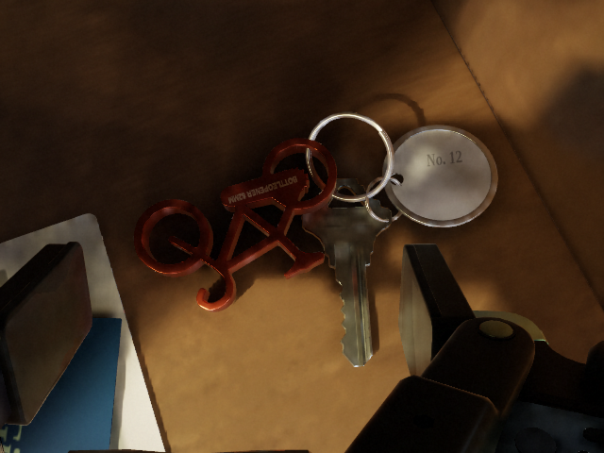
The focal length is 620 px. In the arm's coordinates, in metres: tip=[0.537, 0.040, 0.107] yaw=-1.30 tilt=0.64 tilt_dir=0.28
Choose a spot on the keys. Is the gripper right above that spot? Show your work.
Keys: at (460, 193)
Spot straight below the gripper: (253, 281)
Error right in the image ≈ 0.055 m
Error up in the image ≈ 0.023 m
Image right, in the arm's axes = (cos(yaw), sin(yaw)) = (cos(-1.30), sin(-1.30)) = (0.267, -0.964)
Image up, in the arm's axes = (-sin(yaw), cos(yaw)) = (0.964, 0.267)
Move = error right × image right + error up × image up = 0.055 × (0.267, -0.964) + 0.023 × (0.964, 0.267) = (0.037, -0.047) m
New position = tip + move = (0.537, 0.040) + (0.037, -0.047) = (0.574, -0.007) m
Length of the move = √(0.037² + (-0.047)²) = 0.060 m
Lined up (within 0.02 m)? 0.060 ≥ 0.02, so no
